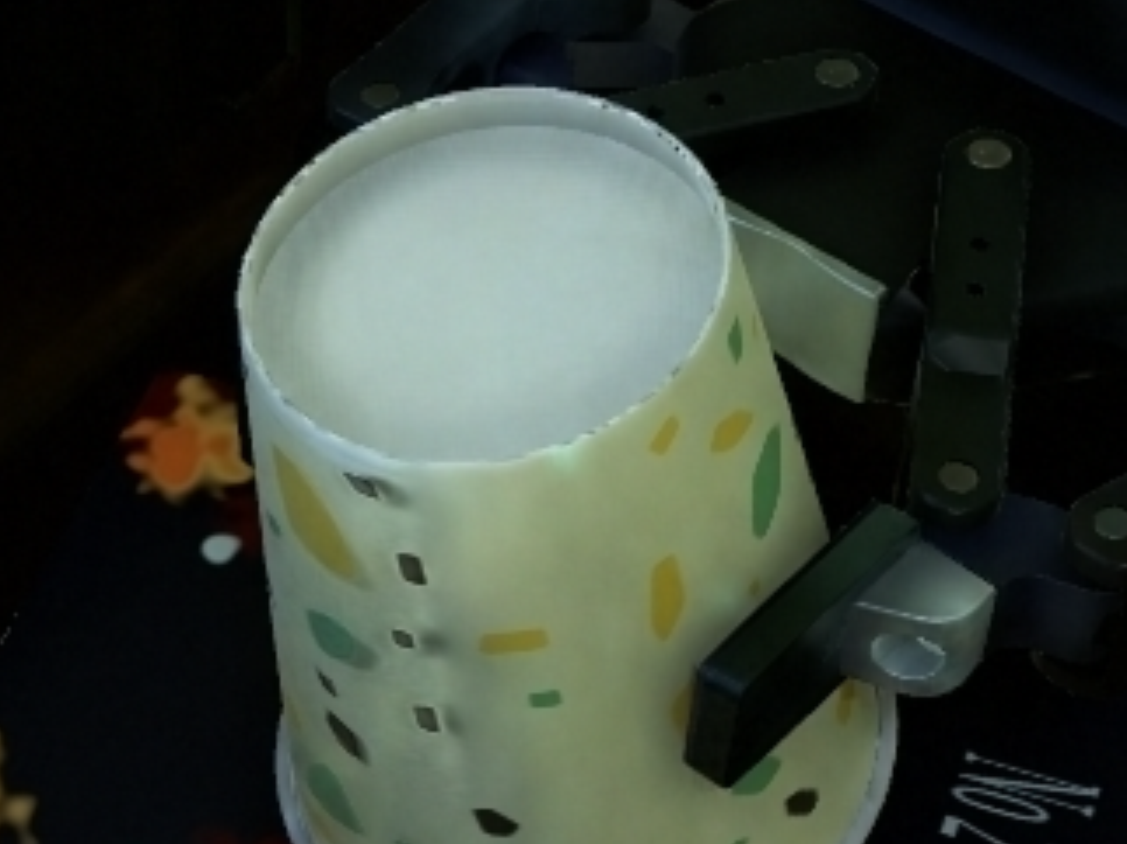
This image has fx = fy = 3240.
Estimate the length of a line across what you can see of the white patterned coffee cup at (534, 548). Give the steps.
Actual size ≈ 7.4 cm
Edge pixels: (273, 640), (804, 454)
Size in the image = sqrt((804 - 273)^2 + (640 - 454)^2) = 563 px
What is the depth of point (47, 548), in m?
0.592
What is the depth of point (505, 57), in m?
0.492
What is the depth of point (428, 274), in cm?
39.9
